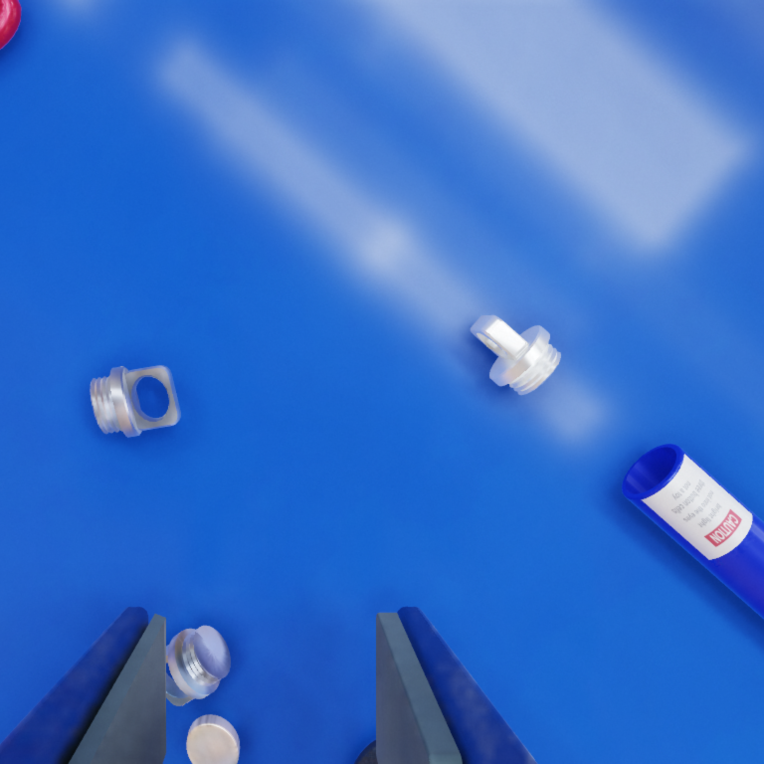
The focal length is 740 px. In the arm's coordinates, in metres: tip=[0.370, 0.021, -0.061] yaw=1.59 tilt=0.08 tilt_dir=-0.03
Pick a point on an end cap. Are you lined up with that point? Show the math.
End cap: pixel (210, 653)
Where the gripper would land: (277, 599)
Gap right in the picture ≈ -0.012 m
Gap up in the picture ≈ -0.007 m
Picture right, in the arm's axes = (cos(yaw), sin(yaw)) = (cos(1.59), sin(1.59)) = (-0.019, 1.000)
Picture up, in the arm's axes = (-sin(yaw), cos(yaw)) = (-1.000, -0.019)
Move = gap right × picture right + gap up × picture up = -0.012 × (-0.019, 1.000) + (-0.007) × (-1.000, -0.019) = (0.007, -0.012) m
Goal = tip + move = (0.370, 0.021) + (0.007, -0.012) = (0.377, 0.009) m
Distance to move = √(0.007² + (-0.012)²) = 0.014 m
Lined up (within 0.02 m)? 0.014 < 0.02, so yes
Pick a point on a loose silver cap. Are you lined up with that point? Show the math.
Loose silver cap: pixel (120, 394)
Where the gripper would land: (277, 599)
Gap right in the picture ≈ -0.026 m
Gap up in the picture ≈ 0.041 m
Picture right, in the arm's axes = (cos(yaw), sin(yaw)) = (cos(1.59), sin(1.59)) = (-0.019, 1.000)
Picture up, in the arm's axes = (-sin(yaw), cos(yaw)) = (-1.000, -0.019)
Move = gap right × picture right + gap up × picture up = -0.026 × (-0.019, 1.000) + 0.041 × (-1.000, -0.019) = (-0.041, -0.027) m
Goal = tip + move = (0.370, 0.021) + (-0.041, -0.027) = (0.329, -0.006) m
Distance to move = √((-0.041)² + (-0.027)²) = 0.049 m
Lined up (within 0.02 m)? 0.049 ≥ 0.02, so no
